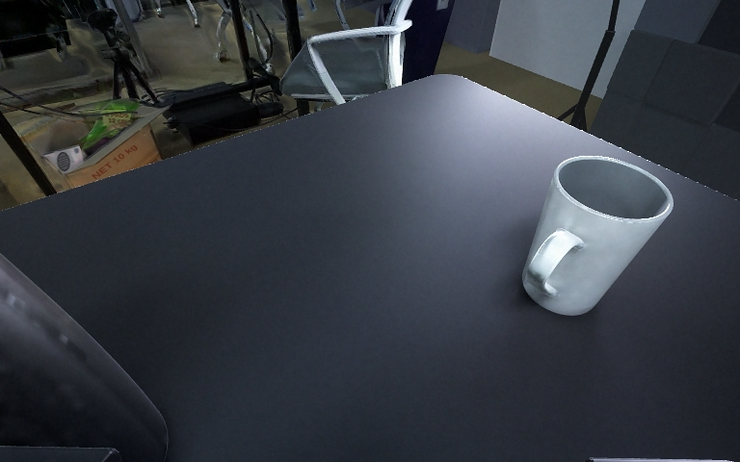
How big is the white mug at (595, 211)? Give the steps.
Real size ≈ 14.1 cm
Endpoints: (529, 294), (633, 165)
Apparent size = √((633 − 529)² + (294 − 165)²) = 166 px
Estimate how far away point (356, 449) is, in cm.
28.4
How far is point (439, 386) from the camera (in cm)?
31.9
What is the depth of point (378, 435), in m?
0.291
